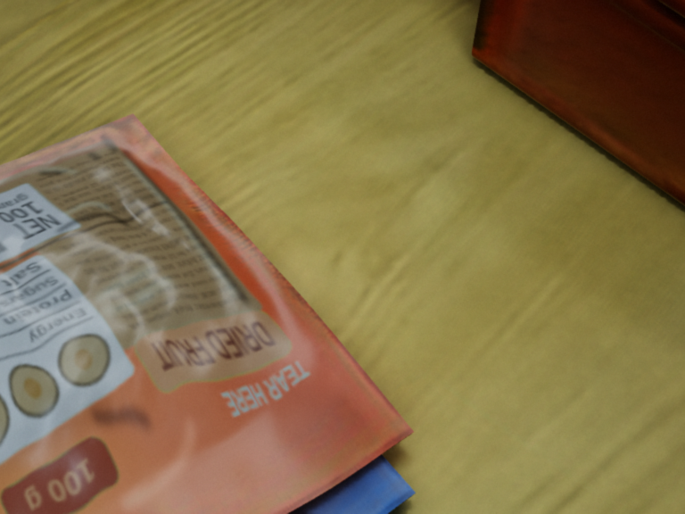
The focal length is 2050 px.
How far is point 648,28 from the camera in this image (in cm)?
67.0

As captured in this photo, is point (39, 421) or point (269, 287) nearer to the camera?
point (39, 421)

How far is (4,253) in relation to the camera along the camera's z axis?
2.083ft

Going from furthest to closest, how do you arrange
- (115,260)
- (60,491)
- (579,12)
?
(579,12) → (115,260) → (60,491)

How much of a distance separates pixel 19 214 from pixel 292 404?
0.356 ft

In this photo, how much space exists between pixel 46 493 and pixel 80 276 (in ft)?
0.245

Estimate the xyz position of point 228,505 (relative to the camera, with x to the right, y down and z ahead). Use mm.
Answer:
(-33, 73, 599)

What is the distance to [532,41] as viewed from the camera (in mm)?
716

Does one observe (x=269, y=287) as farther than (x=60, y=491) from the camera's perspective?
Yes

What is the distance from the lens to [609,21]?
0.682 meters

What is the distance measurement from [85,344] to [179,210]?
0.065 metres

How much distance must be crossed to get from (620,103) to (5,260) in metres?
0.217

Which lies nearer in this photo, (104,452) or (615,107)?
(104,452)

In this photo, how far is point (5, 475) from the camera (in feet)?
1.940

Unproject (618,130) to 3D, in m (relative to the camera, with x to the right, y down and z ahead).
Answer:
(0.095, -0.044, 0.708)

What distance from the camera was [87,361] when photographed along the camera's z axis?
2.014 ft

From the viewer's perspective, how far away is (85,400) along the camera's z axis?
606 millimetres

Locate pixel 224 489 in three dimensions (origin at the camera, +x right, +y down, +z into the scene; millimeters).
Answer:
(-35, 68, 602)

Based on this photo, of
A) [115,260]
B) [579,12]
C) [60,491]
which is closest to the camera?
[60,491]

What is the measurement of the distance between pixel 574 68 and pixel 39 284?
0.204 meters

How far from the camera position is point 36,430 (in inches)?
23.59

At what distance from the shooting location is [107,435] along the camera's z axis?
60.3cm

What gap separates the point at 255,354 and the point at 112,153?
0.092 meters
